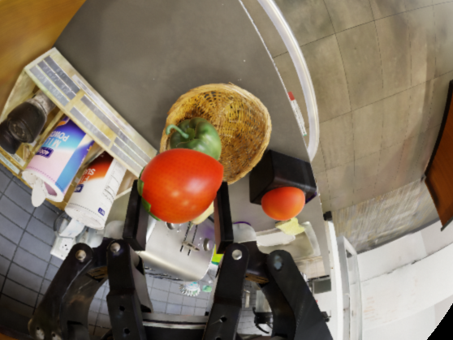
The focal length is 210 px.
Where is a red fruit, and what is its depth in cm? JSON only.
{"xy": [169, 186], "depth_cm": 9.6}
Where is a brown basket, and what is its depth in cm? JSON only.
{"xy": [223, 109], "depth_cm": 32.4}
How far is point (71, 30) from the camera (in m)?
0.250
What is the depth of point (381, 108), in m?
1.079
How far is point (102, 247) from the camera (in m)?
0.086
